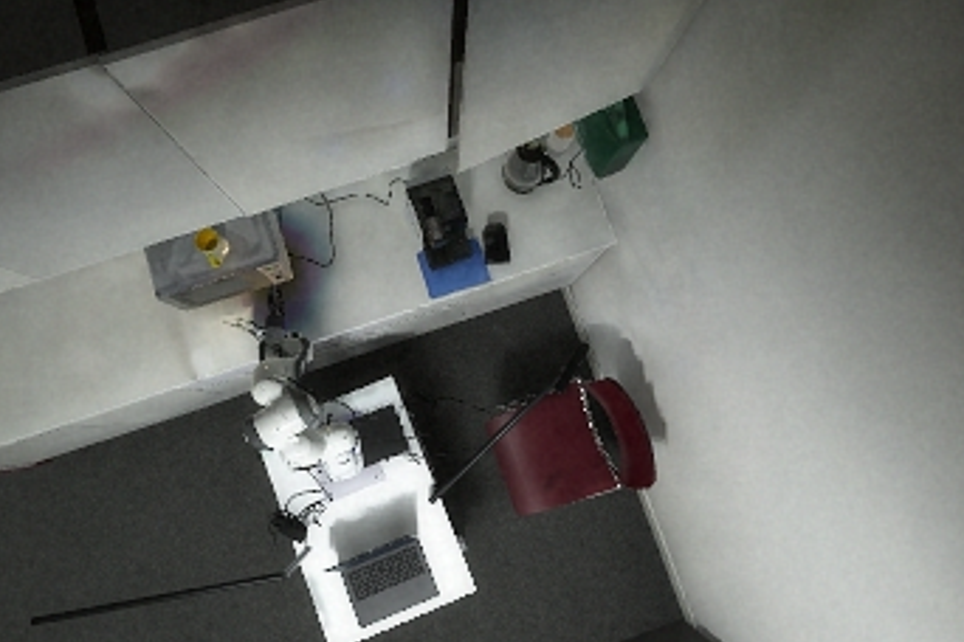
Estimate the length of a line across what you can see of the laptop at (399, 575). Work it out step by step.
Actual span ≈ 32.5 cm
Endpoints: (349, 596), (428, 563)
Apparent span = √((428 - 349)² + (596 - 563)²) = 86 px
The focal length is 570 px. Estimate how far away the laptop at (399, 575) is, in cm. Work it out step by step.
Distance from the camera = focal length × actual span / apparent span = 570 × 32.5 / 86 = 215.4 cm
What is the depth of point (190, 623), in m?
2.902
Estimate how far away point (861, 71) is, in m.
1.024
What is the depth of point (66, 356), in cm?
219.7
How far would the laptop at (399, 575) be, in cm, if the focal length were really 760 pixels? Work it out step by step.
Distance from the camera = focal length × actual span / apparent span = 760 × 32.5 / 86 = 287.2 cm
